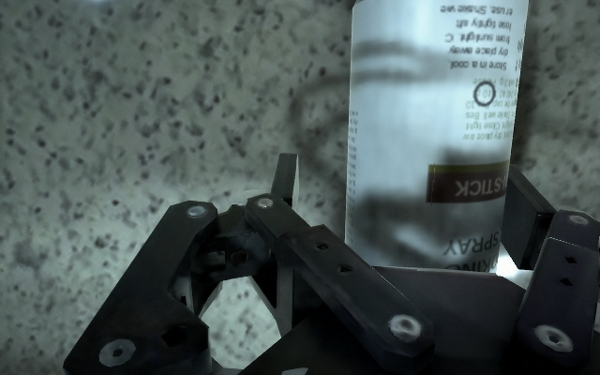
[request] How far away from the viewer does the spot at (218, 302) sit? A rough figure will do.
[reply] approx. 19cm
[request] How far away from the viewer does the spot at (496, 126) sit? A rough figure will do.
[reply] approx. 12cm
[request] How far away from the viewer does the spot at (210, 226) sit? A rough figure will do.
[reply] approx. 11cm
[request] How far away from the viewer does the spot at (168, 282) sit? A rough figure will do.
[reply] approx. 9cm
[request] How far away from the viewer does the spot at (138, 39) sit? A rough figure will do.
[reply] approx. 17cm
